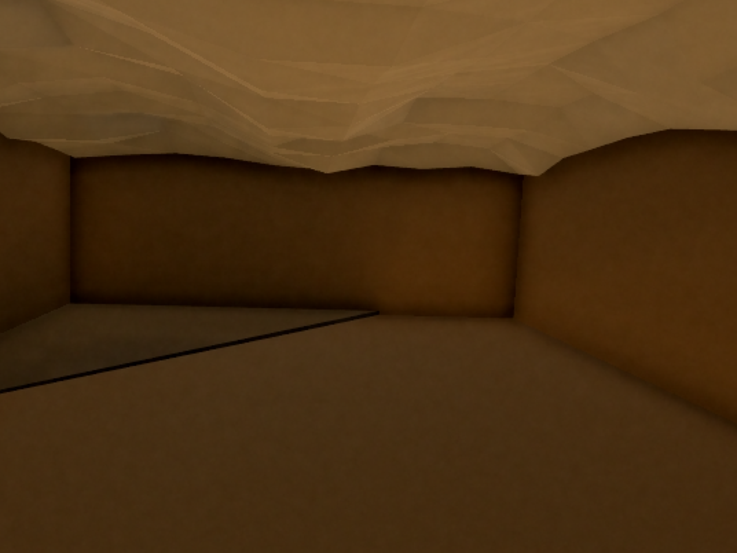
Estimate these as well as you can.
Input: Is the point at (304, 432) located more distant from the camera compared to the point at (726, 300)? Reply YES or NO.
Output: NO.
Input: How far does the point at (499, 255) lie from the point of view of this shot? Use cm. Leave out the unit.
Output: 33.3
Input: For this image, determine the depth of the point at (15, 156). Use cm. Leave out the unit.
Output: 24.3
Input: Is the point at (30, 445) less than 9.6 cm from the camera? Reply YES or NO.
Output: NO.
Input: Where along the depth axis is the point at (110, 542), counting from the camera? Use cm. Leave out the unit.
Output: 9.6
